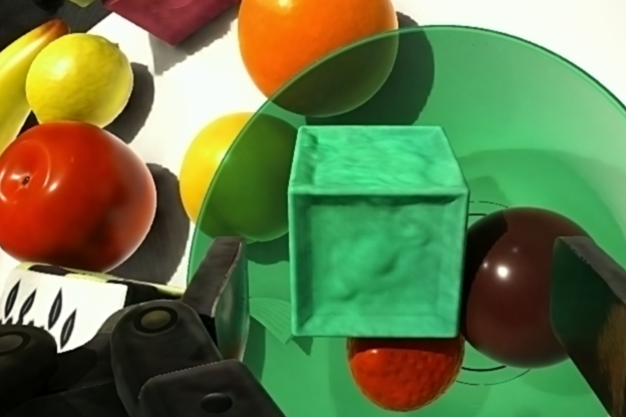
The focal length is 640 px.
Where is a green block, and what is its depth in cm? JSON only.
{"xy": [380, 283], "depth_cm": 20.2}
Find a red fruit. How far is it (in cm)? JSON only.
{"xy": [57, 187], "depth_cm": 28.4}
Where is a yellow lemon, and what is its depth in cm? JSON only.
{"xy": [58, 82], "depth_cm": 33.9}
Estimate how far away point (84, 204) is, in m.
0.287
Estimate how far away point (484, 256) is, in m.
0.203
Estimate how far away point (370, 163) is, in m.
0.209
